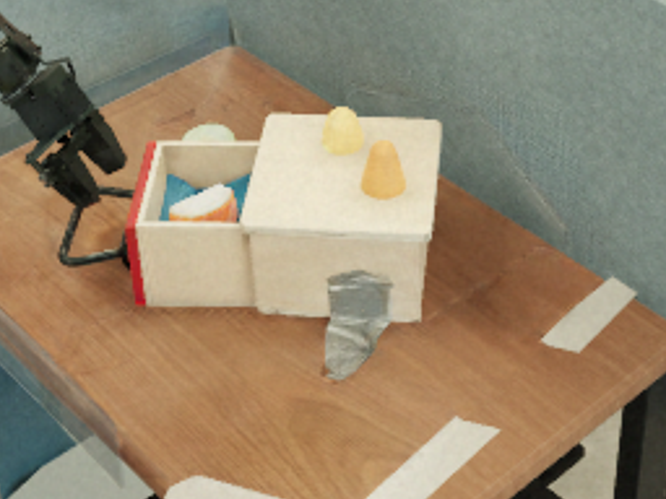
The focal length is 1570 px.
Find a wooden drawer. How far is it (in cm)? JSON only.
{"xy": [170, 258], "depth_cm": 125.7}
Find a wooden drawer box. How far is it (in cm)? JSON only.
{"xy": [318, 271], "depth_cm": 124.5}
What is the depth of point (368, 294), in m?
1.253
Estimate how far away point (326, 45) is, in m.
1.502
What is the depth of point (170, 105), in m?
1.517
